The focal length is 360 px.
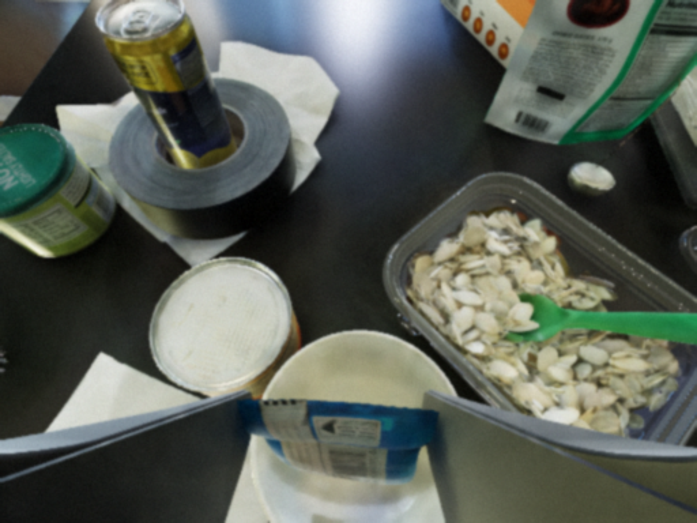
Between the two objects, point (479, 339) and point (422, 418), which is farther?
point (479, 339)

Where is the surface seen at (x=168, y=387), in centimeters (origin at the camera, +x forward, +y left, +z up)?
(26.2, 13.0, -9.1)

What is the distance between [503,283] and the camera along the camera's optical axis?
0.242 meters

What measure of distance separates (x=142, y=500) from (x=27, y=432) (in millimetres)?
288

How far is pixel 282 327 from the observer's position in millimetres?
223

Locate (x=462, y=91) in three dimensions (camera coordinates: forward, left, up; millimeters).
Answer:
(414, -129, 193)

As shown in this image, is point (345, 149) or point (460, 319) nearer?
point (460, 319)

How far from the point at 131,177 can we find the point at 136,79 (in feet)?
0.268

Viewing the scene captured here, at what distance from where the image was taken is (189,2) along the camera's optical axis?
1.644 feet

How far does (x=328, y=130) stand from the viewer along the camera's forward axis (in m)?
0.386

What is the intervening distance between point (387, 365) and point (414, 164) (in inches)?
8.36

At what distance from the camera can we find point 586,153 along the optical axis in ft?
1.215

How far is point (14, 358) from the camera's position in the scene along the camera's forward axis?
0.896 ft

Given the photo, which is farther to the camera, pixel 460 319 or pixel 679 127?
pixel 679 127

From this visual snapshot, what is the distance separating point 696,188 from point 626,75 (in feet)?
0.359

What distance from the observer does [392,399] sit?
241 mm

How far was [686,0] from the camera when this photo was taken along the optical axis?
9.98 inches
